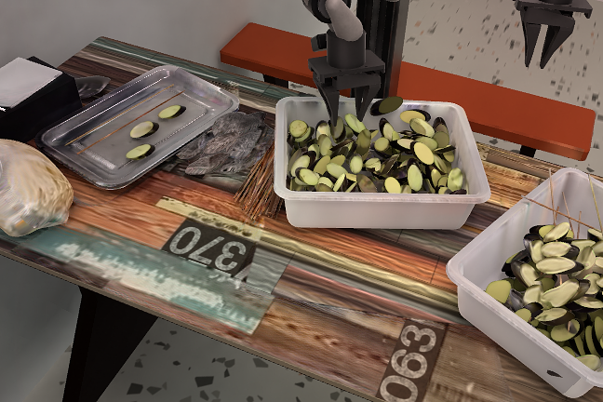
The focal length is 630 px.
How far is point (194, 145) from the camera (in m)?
1.074
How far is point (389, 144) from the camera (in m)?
1.034
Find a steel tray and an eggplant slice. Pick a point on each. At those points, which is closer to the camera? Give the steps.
Steel tray: pixel (205, 110), depth: about 115.4 cm
Eggplant slice: pixel (415, 168), depth: about 99.5 cm
Compare the depths: 99.5 < 115.4
Closer: eggplant slice
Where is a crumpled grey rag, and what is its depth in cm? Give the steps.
Location: (222, 154)
Edges: (188, 164), (266, 125)
Span in pixels = sqrt((266 - 188)^2 + (164 - 125)^2) = 87 px
True span: about 14.8 cm
Distance = focal length * true span / span in pixels = 630 * 14.8 / 87 = 107.2 cm
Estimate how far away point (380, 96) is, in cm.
158.3
